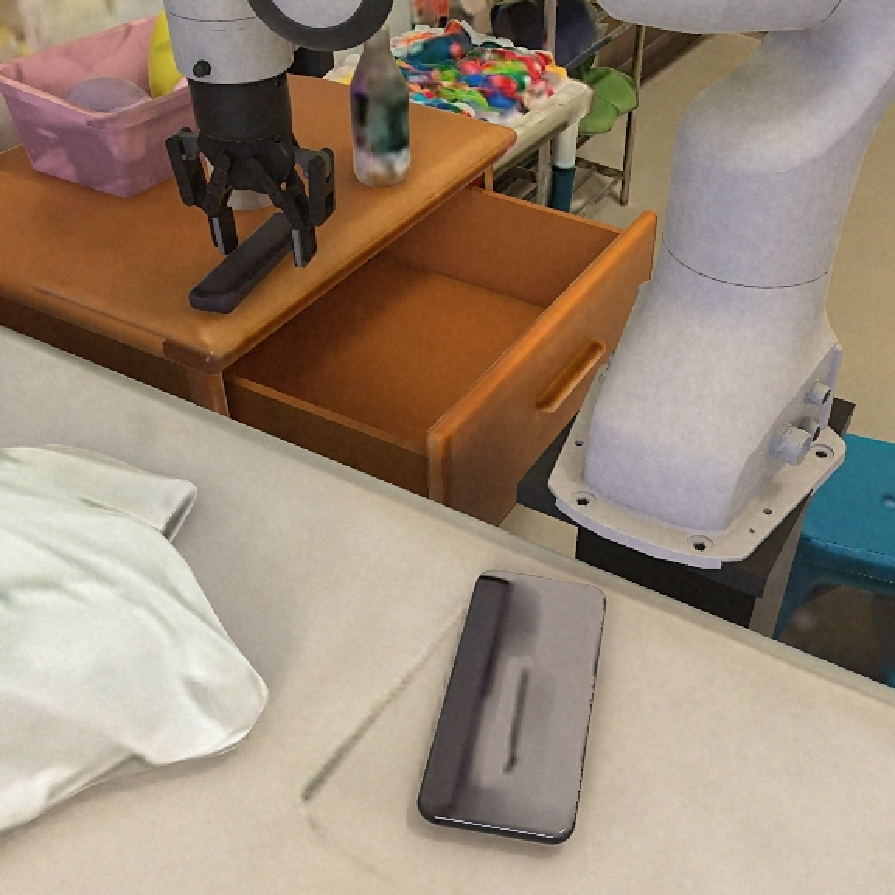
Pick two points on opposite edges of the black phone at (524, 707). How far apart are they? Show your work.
Physical size ≈ 7.7 cm
Edges: (445, 693), (590, 719)
Size in the image = √((590 − 445)² + (719 − 693)²) = 147 px
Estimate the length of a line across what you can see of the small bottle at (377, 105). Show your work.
Physical size ≈ 5.6 cm
Edges: (349, 107), (408, 104)
Size in the image = √((408 − 349)² + (107 − 104)²) = 59 px
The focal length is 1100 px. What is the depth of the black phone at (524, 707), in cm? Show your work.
Depth = focal length × physical size / size in the image = 1100 × 7.7 / 147 = 57.6 cm
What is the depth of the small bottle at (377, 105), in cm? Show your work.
Depth = focal length × physical size / size in the image = 1100 × 5.6 / 59 = 104.4 cm
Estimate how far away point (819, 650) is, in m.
1.305
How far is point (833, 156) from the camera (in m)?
0.614
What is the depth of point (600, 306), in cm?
108.9
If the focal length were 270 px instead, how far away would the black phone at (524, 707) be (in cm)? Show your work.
Depth = focal length × physical size / size in the image = 270 × 7.7 / 147 = 14.1 cm
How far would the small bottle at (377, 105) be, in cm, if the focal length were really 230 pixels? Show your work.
Depth = focal length × physical size / size in the image = 230 × 5.6 / 59 = 21.8 cm
